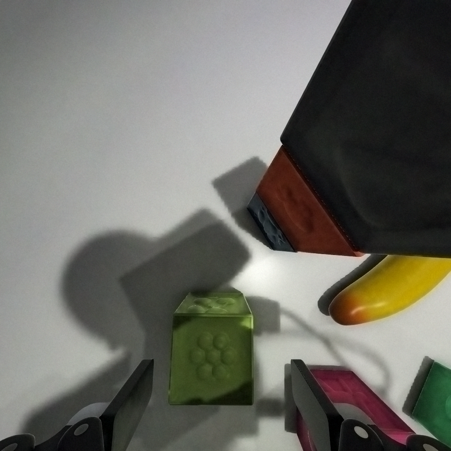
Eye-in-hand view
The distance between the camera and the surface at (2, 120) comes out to 7.2 in.
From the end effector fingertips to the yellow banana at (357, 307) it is 4.6 in.
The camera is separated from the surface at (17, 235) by 6.5 in.
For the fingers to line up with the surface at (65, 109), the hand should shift 7.1 in left.
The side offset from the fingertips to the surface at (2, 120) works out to 9.8 in left.
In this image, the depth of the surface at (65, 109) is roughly 7.3 in.
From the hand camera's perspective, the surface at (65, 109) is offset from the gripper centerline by 9.3 in up.
